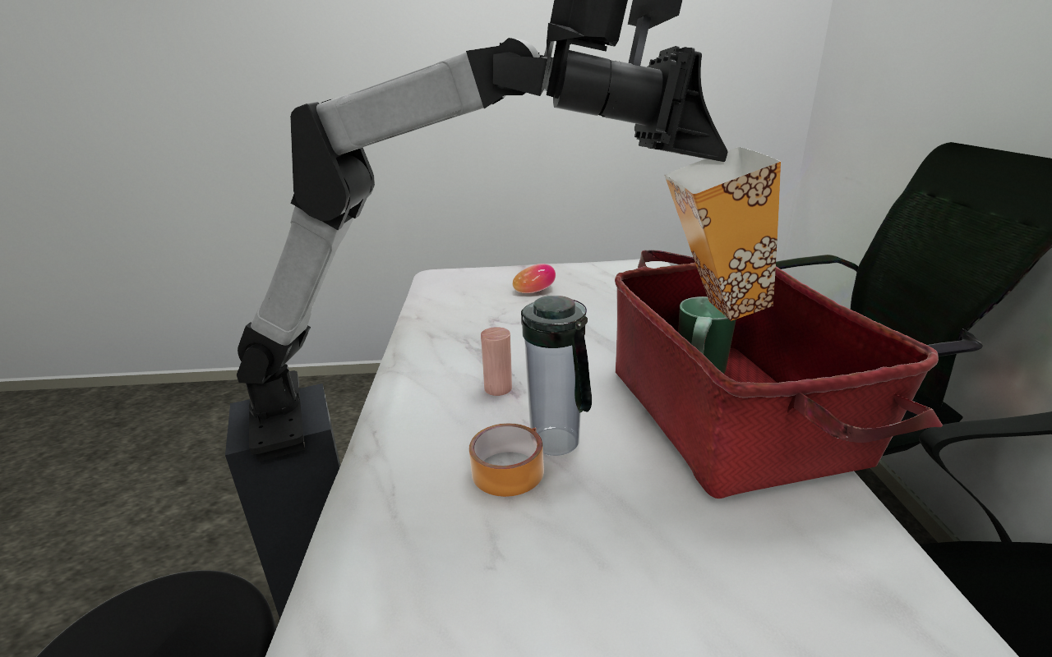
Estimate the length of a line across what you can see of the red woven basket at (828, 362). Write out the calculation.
Real size ≈ 40.3 cm
Opposite edges: (617, 374), (927, 371)
Size in the image = √((927 - 617)² + (374 - 371)²) = 310 px
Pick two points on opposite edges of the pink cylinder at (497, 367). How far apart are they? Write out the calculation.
Real size ≈ 10.9 cm
Opposite edges: (494, 326), (499, 395)
Size in the image = √((499 - 494)² + (395 - 326)²) = 69 px
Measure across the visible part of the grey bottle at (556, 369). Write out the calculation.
Real size ≈ 21.4 cm
Opposite edges: (552, 295), (561, 454)
Size in the image = √((561 - 552)² + (454 - 295)²) = 159 px
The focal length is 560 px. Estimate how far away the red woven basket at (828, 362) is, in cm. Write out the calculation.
Distance from the camera = focal length × real size / size in the image = 560 × 40.3 / 310 = 72.8 cm
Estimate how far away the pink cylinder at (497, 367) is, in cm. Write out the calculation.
Distance from the camera = focal length × real size / size in the image = 560 × 10.9 / 69 = 88.5 cm
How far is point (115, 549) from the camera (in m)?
1.550
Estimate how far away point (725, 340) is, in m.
0.856
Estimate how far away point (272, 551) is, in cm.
85.9
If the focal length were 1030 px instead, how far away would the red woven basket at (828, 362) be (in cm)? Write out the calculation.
Distance from the camera = focal length × real size / size in the image = 1030 × 40.3 / 310 = 133.9 cm
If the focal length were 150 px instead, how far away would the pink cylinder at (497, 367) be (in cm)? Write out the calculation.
Distance from the camera = focal length × real size / size in the image = 150 × 10.9 / 69 = 23.7 cm
